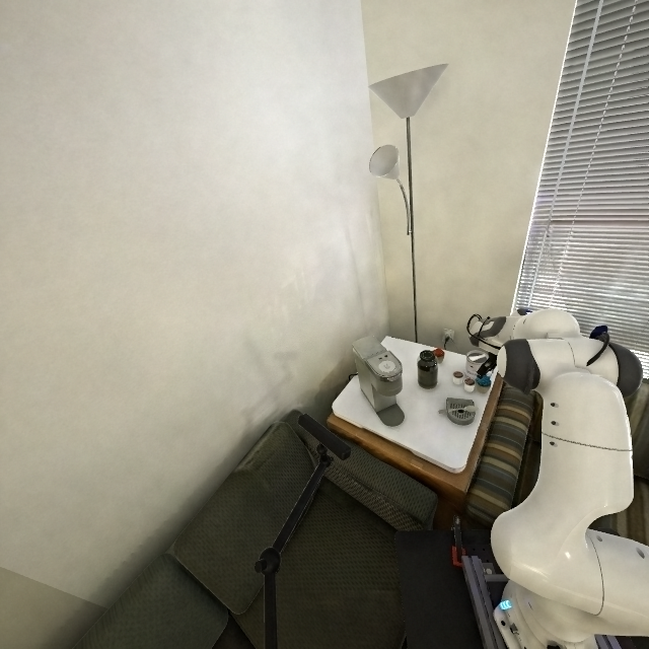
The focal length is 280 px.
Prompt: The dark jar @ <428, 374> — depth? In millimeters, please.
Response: 1264 mm

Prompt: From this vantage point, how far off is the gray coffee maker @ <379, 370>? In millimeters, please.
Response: 1062 mm

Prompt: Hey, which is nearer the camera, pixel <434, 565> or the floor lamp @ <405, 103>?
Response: Pixel <434, 565>

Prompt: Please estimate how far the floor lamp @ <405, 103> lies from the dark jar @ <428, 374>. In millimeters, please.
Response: 1057 mm

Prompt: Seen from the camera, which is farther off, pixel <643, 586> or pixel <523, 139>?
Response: Pixel <523, 139>

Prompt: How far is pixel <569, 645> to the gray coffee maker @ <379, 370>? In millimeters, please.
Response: 723 mm

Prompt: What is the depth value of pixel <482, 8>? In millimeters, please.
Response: 1029 mm

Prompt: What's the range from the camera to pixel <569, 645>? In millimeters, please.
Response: 508 mm

